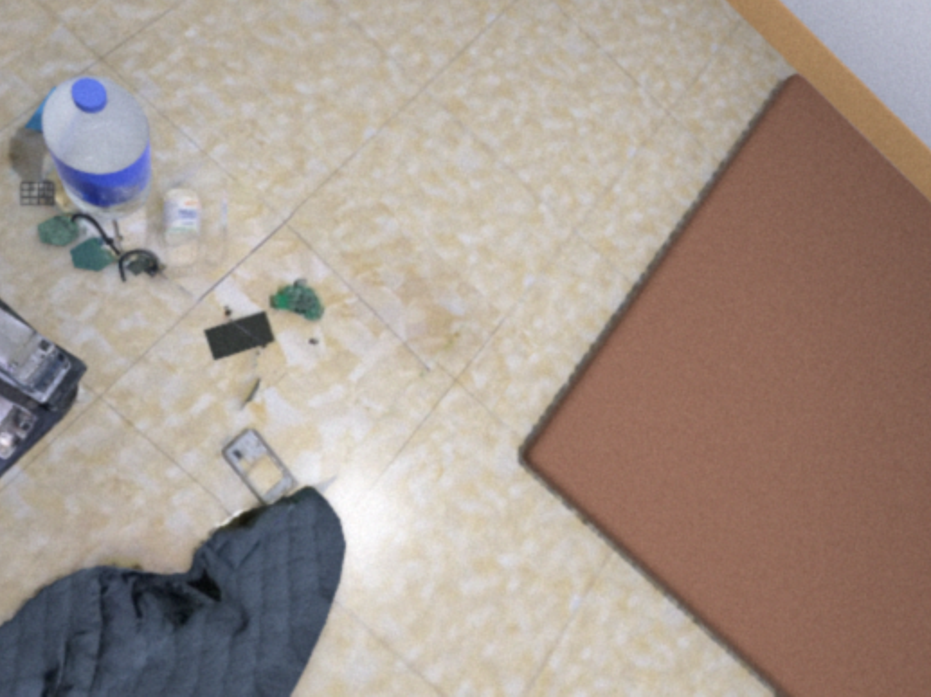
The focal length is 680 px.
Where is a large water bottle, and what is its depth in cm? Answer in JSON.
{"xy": [98, 182], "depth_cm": 114.9}
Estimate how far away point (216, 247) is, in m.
1.38
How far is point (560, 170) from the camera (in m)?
1.68
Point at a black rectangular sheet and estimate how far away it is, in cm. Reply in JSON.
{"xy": [258, 332], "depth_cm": 135.6}
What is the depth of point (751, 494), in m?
1.53
